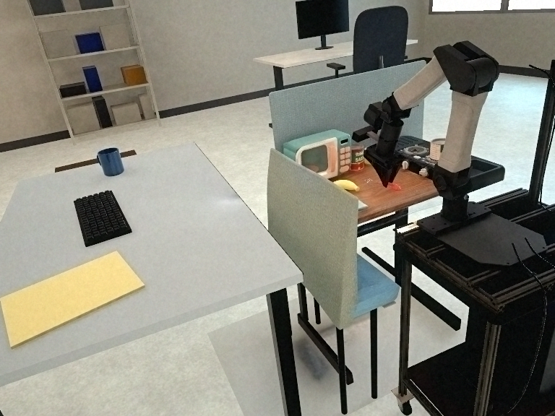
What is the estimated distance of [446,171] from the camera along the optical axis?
1.047m

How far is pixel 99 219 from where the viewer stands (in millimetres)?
1283

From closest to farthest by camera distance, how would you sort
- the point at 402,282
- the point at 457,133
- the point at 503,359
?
the point at 457,133
the point at 402,282
the point at 503,359

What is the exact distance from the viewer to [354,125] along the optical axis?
159.6 centimetres

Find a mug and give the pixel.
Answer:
(103, 157)

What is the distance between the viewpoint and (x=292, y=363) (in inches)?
42.96

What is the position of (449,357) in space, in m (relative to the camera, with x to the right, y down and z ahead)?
(0.565, 0.491, 1.377)

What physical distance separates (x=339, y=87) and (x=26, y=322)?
3.889 ft

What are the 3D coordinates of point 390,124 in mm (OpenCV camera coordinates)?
(319, -236, 1186)

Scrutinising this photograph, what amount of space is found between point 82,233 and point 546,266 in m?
1.233

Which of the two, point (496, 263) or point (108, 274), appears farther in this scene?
point (108, 274)

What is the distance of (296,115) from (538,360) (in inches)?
40.74

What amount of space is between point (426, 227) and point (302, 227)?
38.8cm

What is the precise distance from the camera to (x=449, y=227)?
3.516 feet

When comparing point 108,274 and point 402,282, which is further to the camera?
point 402,282

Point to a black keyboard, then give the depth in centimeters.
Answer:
(95, 222), 129.0 centimeters

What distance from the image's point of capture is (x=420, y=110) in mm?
1711

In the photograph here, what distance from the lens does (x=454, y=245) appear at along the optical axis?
3.327 feet

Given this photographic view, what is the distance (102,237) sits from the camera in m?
1.196
